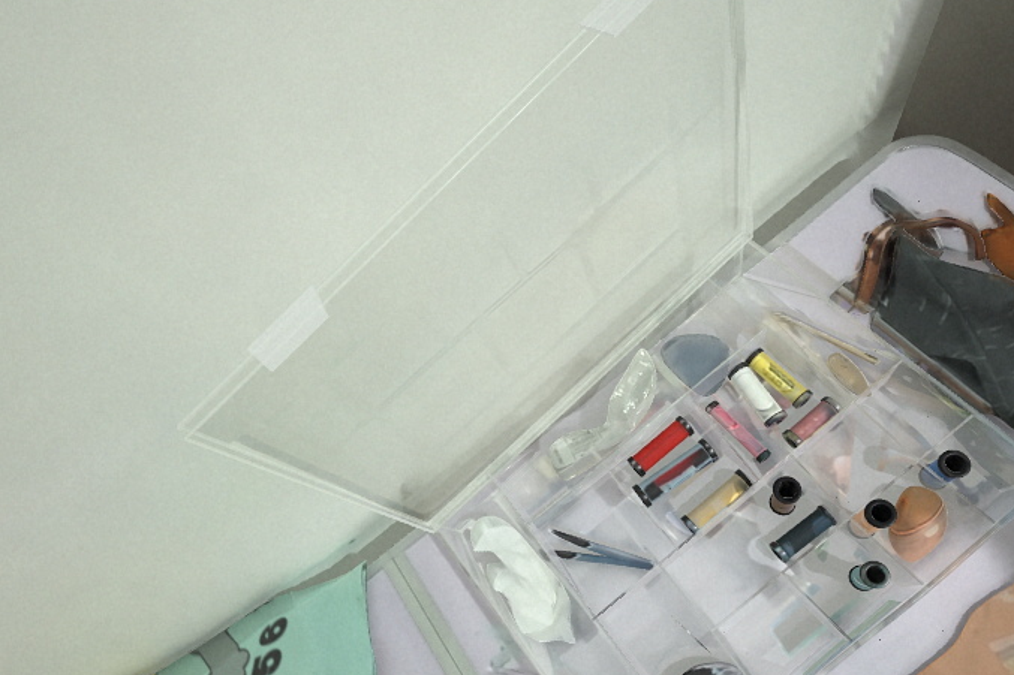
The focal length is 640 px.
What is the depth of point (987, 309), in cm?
47.6
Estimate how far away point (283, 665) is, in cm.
52.2
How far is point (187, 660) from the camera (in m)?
0.55
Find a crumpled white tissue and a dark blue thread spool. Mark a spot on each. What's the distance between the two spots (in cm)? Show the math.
Crumpled white tissue: at (533, 611), depth ≈ 47.0 cm
Dark blue thread spool: at (806, 532), depth ≈ 45.9 cm
Offset in the image plane ≈ 20.4 cm
Depth offset = 47.0 − 45.9 = 1.1 cm
Total distance = √(offset in the image plane² + depth offset²) = √(20.4² + 1.1²) = 20.4 cm
